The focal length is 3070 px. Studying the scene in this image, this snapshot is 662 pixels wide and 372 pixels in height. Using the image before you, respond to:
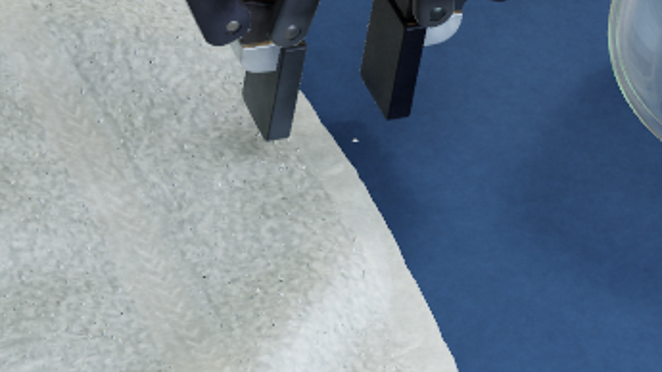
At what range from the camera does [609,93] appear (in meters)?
0.93

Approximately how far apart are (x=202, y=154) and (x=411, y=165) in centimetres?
6.1

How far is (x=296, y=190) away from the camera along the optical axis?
869mm

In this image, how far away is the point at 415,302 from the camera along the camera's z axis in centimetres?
84.4

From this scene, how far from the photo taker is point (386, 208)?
87.5 cm

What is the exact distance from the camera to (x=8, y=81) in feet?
2.92

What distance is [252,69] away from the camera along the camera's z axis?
2.794 feet

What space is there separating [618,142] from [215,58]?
0.401 ft

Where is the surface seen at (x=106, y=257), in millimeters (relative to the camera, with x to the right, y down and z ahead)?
(-61, 20, 838)

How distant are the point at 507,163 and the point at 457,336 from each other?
0.08 metres

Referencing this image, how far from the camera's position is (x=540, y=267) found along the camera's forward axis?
2.833 ft

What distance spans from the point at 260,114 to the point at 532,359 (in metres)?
0.11

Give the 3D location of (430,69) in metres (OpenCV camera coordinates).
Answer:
(0.030, -0.035, 0.926)

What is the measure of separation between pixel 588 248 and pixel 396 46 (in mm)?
79

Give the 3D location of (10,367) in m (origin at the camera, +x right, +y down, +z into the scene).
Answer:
(-0.083, 0.047, 0.799)

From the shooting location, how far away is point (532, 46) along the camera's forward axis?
942 millimetres

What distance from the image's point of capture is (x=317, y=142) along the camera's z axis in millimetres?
891
